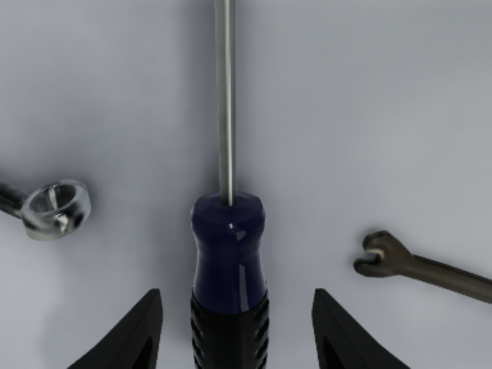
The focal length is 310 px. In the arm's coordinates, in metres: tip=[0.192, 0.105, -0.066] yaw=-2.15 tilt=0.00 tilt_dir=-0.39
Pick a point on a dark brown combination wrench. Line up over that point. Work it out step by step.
Dark brown combination wrench: at (438, 276)
Spot straight below the gripper: (237, 293)
Offset right in the image ≈ 0.094 m
Offset up in the image ≈ -0.016 m (measured in the arm's xy plane; from this camera angle, the point appears above the landing spot)
Image right, in the arm's axes = (cos(yaw), sin(yaw)) = (cos(-2.15), sin(-2.15)) = (-0.547, -0.837)
Image up, in the arm's axes = (-sin(yaw), cos(yaw)) = (0.837, -0.547)
Move = offset right · image right + offset up · image up = 0.094 · (-0.547, -0.837) + (-0.016) · (0.837, -0.547) = (-0.065, -0.070) m
New position = tip + move = (0.192, 0.105) + (-0.065, -0.070) = (0.127, 0.035) m
Distance to move = √((-0.065)² + (-0.070)²) = 0.096 m
Lined up to begin with (within 0.02 m)? 0.096 ≥ 0.02, so no
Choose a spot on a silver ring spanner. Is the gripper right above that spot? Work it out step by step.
Silver ring spanner: at (53, 217)
Spot straight below the gripper: (237, 293)
Offset right in the image ≈ -0.066 m
Offset up in the image ≈ 0.027 m
Image right, in the arm's axes = (cos(yaw), sin(yaw)) = (cos(-2.15), sin(-2.15)) = (-0.547, -0.837)
Image up, in the arm's axes = (-sin(yaw), cos(yaw)) = (0.837, -0.547)
Move = offset right · image right + offset up · image up = -0.066 · (-0.547, -0.837) + 0.027 · (0.837, -0.547) = (0.059, 0.040) m
New position = tip + move = (0.192, 0.105) + (0.059, 0.040) = (0.251, 0.145) m
Distance to move = √(0.059² + 0.040²) = 0.071 m
Lined up (within 0.02 m)? 0.071 ≥ 0.02, so no
